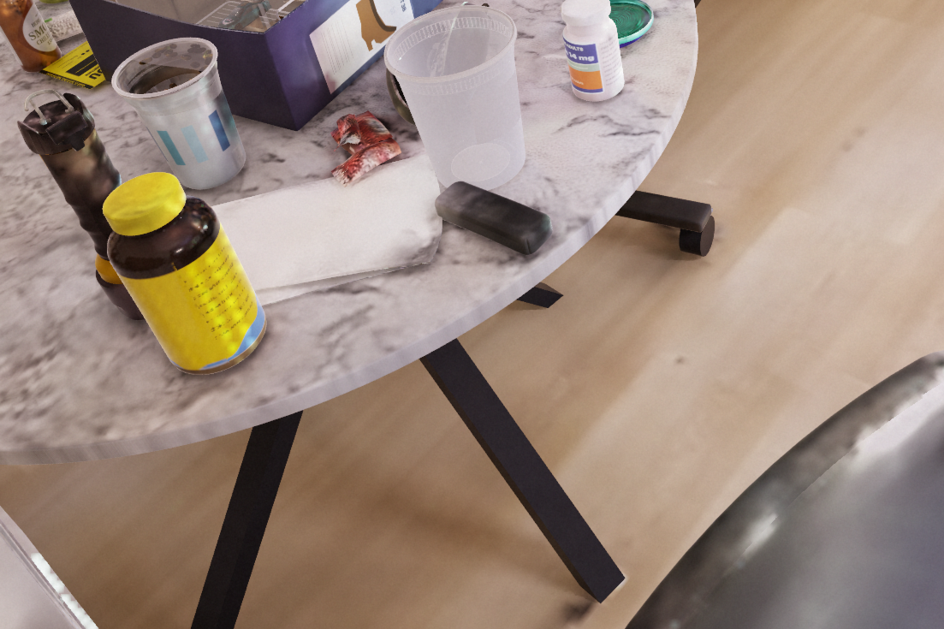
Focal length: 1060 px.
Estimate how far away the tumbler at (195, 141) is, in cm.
97.9
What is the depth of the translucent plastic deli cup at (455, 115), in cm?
96.3
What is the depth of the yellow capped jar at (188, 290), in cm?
78.3
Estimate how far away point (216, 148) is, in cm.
101.4
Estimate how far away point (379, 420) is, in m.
1.750
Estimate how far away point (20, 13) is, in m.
1.236
